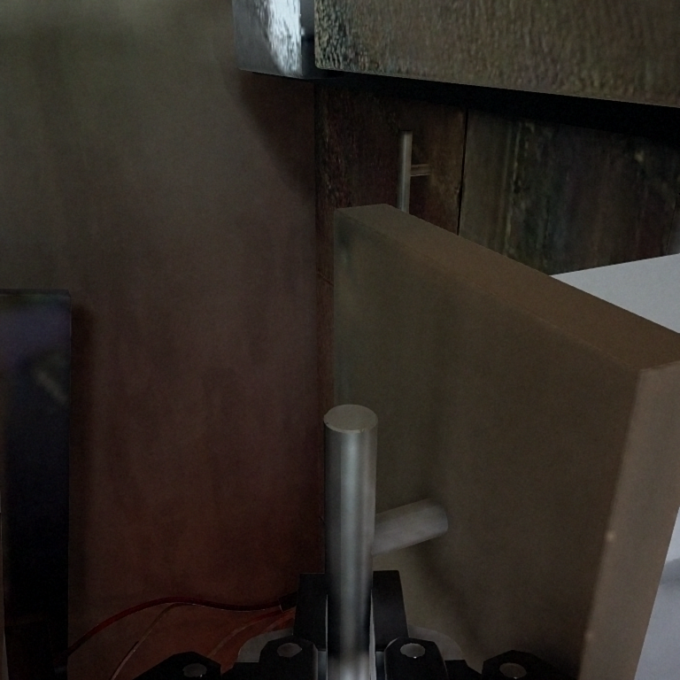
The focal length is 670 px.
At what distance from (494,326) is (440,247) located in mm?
34

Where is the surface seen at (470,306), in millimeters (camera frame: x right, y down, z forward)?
(28, -7, 145)

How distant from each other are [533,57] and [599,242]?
151 millimetres

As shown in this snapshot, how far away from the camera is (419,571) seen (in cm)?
19.0

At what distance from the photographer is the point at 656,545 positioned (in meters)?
0.13

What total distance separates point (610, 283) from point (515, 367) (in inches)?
4.54

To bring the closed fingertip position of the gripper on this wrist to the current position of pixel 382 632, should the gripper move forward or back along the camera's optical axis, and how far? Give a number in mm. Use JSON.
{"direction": "back", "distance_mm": 33}

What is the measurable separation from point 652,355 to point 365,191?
0.65 meters

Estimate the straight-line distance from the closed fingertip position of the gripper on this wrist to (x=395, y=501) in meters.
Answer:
0.03

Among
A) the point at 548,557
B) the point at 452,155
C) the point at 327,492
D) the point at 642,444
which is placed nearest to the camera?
the point at 642,444

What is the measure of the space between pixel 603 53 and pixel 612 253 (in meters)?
0.17

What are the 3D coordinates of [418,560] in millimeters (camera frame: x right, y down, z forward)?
(22, 62, 190)

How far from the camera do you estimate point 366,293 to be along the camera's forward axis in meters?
0.19

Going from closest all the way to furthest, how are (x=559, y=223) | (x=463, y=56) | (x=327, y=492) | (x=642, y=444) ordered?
(x=642, y=444) < (x=327, y=492) < (x=463, y=56) < (x=559, y=223)

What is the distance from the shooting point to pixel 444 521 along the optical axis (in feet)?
0.56

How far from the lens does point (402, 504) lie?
0.19 metres

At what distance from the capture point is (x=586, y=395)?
0.384 feet

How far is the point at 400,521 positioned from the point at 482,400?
0.04m

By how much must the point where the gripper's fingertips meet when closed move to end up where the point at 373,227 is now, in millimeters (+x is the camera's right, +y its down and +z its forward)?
(7, -102, 1)

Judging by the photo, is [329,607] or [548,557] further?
[329,607]

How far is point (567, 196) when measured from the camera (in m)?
0.46

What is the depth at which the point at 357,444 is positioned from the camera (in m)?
0.15

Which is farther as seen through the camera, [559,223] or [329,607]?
[559,223]

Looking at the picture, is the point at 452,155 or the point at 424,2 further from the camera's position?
the point at 452,155

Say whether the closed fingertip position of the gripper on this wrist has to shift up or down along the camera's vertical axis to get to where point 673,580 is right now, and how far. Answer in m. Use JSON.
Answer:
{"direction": "down", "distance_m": 0.051}

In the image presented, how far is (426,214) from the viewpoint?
2.070 feet

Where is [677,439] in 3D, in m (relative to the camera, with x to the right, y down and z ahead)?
(0.058, 0.017, 0.116)
